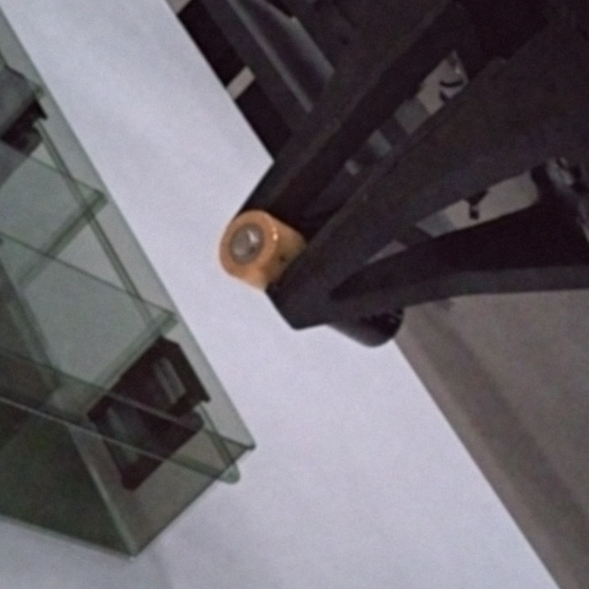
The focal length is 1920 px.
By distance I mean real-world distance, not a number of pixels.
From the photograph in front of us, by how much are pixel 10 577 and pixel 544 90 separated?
15.6 cm

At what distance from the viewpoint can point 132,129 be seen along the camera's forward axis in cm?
72.7

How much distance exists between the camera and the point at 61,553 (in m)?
0.433

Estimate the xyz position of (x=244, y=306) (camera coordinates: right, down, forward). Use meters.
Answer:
(-0.017, 0.004, 0.665)

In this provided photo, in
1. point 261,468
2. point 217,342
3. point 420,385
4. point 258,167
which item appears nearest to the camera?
point 261,468

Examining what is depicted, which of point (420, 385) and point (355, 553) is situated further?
point (420, 385)

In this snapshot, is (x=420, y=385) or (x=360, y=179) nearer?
(x=360, y=179)

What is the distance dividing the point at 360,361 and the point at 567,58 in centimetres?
37.6

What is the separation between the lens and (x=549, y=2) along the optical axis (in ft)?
1.200

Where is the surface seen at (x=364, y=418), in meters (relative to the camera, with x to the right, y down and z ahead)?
(0.024, 0.043, 0.670)

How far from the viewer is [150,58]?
0.828m

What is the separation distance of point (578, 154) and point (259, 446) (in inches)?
9.41

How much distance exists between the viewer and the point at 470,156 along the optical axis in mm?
356

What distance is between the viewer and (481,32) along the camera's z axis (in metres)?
0.385

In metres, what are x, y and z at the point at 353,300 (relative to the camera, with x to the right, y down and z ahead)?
(0.012, 0.001, 0.383)

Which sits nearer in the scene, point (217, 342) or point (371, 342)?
point (371, 342)

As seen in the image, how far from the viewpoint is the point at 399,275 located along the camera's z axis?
0.386m

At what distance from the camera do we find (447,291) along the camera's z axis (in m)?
0.391

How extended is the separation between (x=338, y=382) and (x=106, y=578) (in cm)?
24.9

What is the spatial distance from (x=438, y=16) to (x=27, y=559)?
0.149m

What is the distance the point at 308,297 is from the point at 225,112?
48.5cm

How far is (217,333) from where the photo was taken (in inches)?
24.55

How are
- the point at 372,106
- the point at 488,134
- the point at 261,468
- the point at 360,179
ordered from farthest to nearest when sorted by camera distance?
the point at 261,468 → the point at 360,179 → the point at 372,106 → the point at 488,134
